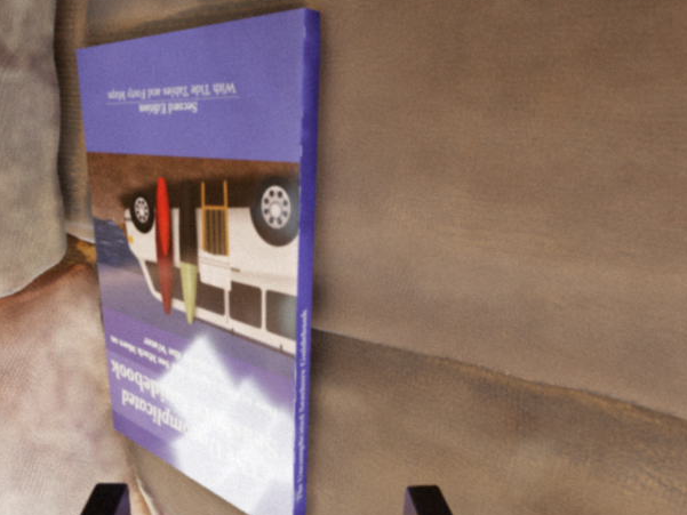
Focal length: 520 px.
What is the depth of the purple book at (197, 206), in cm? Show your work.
Real size ≈ 22.8 cm
Opposite edges: (197, 27), (197, 481)
Size in the image = 481 − 27 = 454 px
Depth = focal length × real size ÷ size in the image = 520 × 22.8 ÷ 454 = 26.1 cm
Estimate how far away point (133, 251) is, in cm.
28.4
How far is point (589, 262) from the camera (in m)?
0.159
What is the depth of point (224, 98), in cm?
21.4
